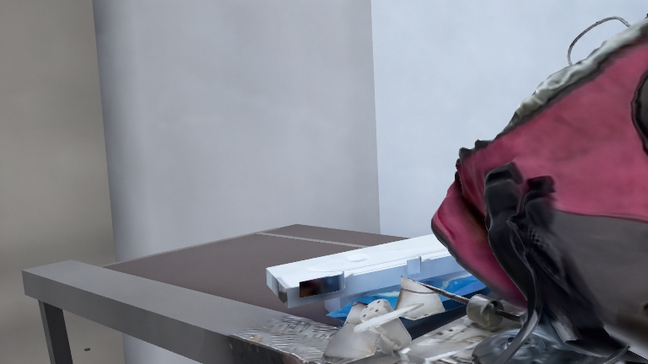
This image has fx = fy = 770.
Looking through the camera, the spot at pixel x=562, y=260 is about 60 cm away.
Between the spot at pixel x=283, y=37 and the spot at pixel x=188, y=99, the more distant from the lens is the spot at pixel x=188, y=99.
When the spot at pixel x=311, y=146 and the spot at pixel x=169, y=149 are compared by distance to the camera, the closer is the spot at pixel x=311, y=146.
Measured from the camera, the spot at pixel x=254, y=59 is 185 cm away.
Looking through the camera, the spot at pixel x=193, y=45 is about 207 cm away.
